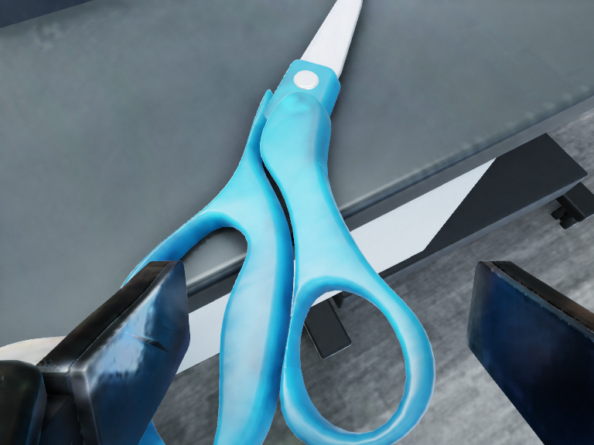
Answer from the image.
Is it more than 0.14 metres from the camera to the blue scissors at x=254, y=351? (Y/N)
N
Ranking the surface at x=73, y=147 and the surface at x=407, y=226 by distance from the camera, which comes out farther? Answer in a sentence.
Seen from the camera, of the surface at x=73, y=147 and the surface at x=407, y=226 the further one is the surface at x=407, y=226.
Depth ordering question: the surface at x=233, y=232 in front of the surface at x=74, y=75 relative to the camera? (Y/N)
Y
